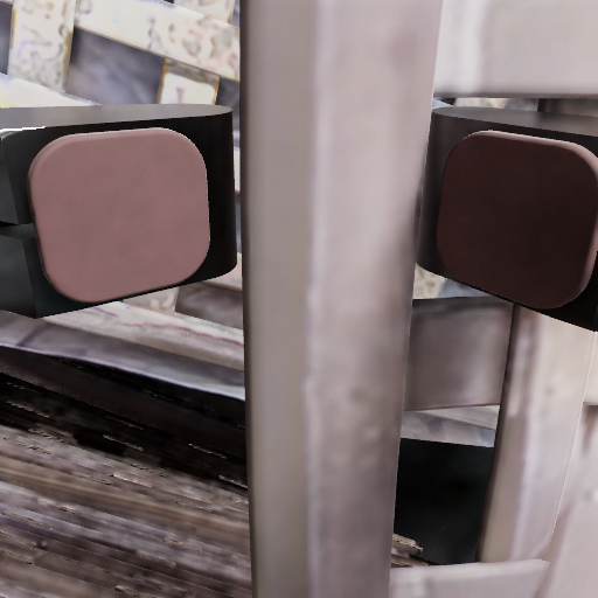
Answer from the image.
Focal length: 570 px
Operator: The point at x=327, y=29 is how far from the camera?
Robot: It's 0.104 m away.
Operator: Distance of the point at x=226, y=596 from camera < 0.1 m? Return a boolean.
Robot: false
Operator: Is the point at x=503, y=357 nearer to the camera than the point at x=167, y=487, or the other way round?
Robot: Pretty sure it's the point at x=503, y=357.
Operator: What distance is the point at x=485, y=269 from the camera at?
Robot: Depth: 0.111 m.
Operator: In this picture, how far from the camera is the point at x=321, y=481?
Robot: It's about 0.140 m away.
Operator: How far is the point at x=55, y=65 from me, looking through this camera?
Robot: 0.321 m or so.
